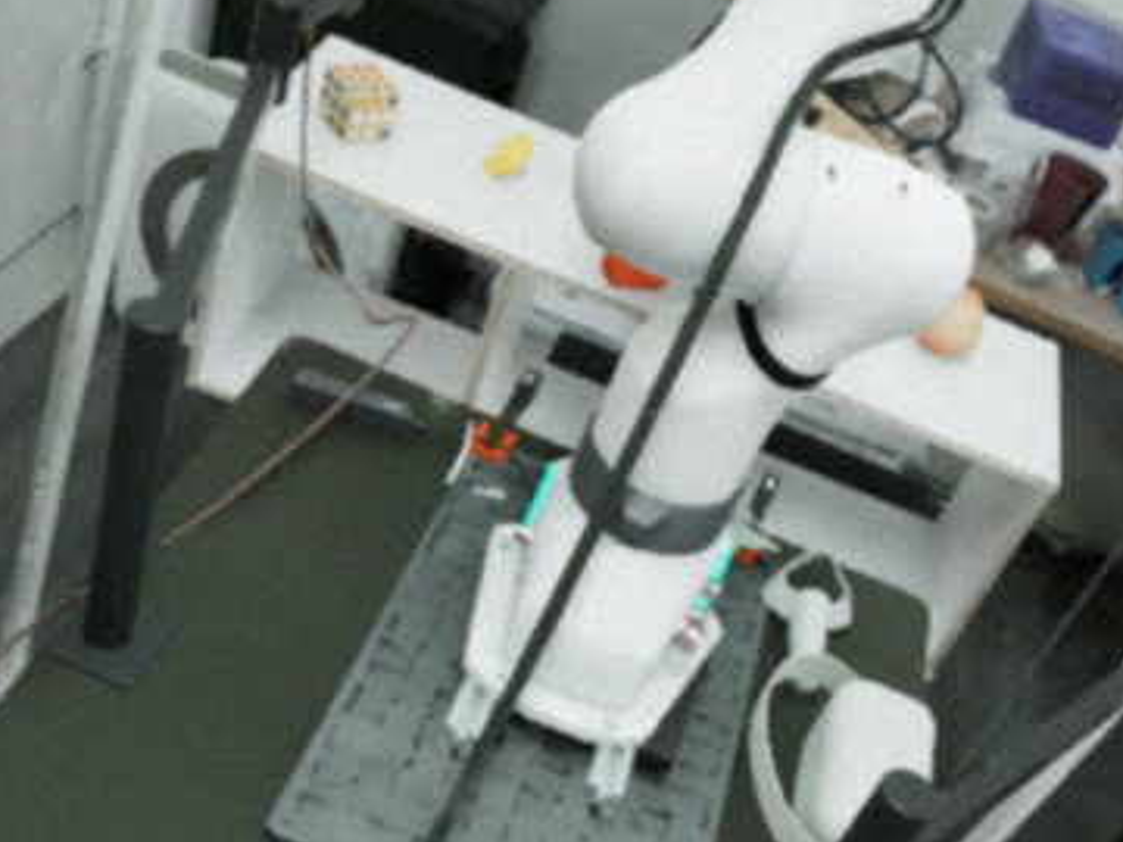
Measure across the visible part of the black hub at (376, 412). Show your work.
Actual span ≈ 5.4 cm
Edges: (346, 402), (411, 424)
Span in the image = √((411 - 346)² + (424 - 402)²) = 69 px
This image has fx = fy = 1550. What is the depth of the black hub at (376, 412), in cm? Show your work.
Distance = focal length × actual span / span in the image = 1550 × 5.4 / 69 = 121.3 cm
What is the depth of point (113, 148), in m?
1.420
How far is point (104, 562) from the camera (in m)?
0.957
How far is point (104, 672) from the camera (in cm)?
99.5
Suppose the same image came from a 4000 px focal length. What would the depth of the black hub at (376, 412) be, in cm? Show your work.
Distance = focal length × actual span / span in the image = 4000 × 5.4 / 69 = 313.0 cm
